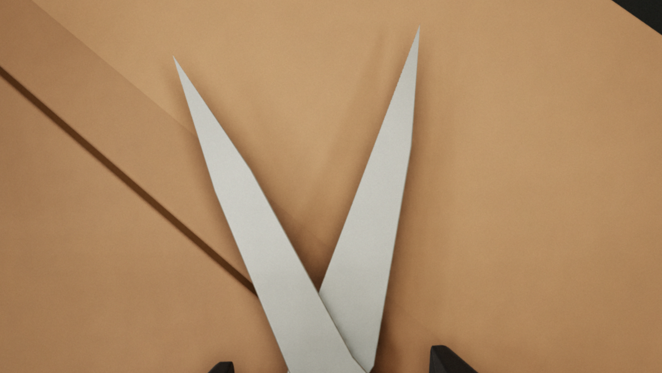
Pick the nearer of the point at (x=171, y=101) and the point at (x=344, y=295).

For the point at (x=171, y=101) versus the point at (x=344, y=295), closer to the camera is the point at (x=344, y=295).

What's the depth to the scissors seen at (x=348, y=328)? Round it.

Measured from the camera, the scissors seen at (x=348, y=328) is 11cm away.

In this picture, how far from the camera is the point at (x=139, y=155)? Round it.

The point at (x=139, y=155) is at a depth of 14cm.

